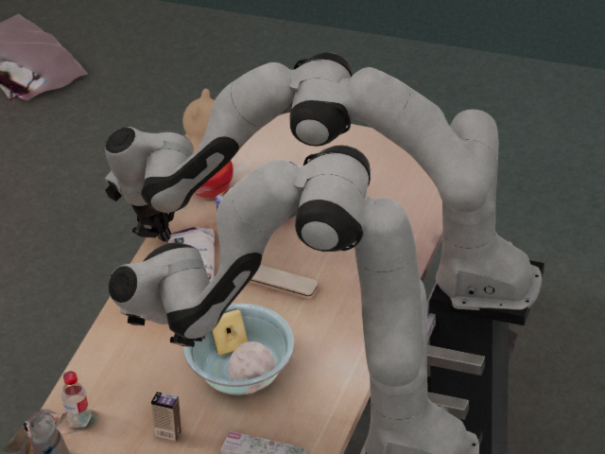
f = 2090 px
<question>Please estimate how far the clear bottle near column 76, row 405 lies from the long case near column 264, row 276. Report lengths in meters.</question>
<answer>0.55</answer>
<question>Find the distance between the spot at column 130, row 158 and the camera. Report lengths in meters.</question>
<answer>4.36</answer>
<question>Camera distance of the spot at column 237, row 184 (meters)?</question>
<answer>3.75</answer>
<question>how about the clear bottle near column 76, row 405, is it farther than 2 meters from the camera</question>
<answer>yes</answer>
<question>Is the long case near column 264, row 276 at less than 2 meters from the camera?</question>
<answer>no</answer>
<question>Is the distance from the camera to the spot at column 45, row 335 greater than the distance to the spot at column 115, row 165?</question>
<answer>yes</answer>
